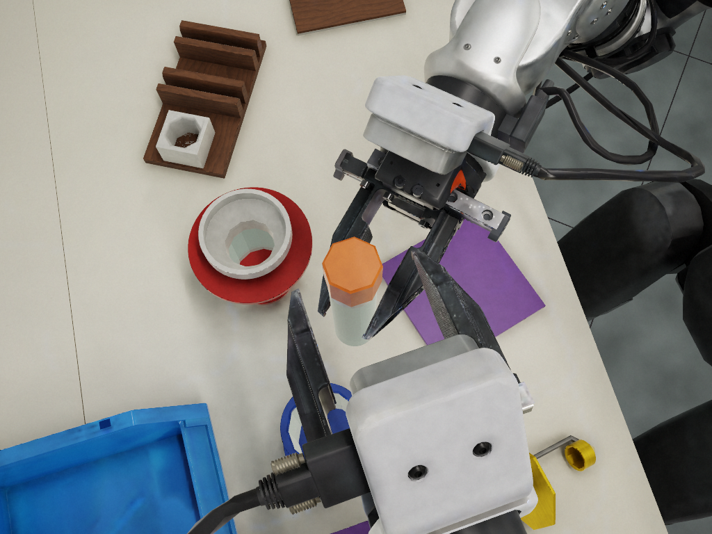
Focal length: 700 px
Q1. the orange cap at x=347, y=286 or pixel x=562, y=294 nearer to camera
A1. orange cap at x=347, y=286

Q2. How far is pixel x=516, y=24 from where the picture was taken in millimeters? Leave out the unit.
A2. 357

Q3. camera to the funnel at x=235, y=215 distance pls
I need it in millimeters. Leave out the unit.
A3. 504

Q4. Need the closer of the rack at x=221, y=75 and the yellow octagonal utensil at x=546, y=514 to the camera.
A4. yellow octagonal utensil

